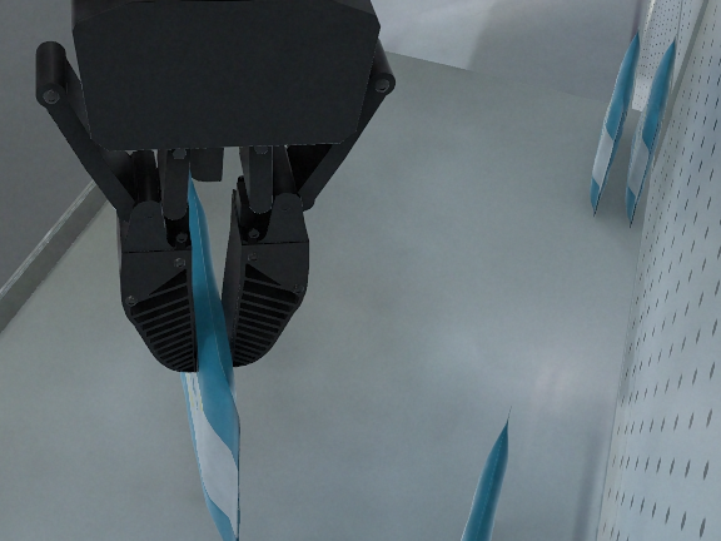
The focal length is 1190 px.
camera depth of pixel (55,77) (centimeters) = 33.1
measured depth of the wipe packet at pixel (616,130) (centimeters) = 77.0
point-to-point distance pixel (289,140)–the wipe packet at pixel (616,130) (centimeters) = 47.2
distance from camera to pixel (312,177) (centimeters) = 36.9
straight-line distance pixel (163,326) to pixel (272,115) (centimeters) = 9.9
range to pixel (272,115) (centimeters) = 33.2
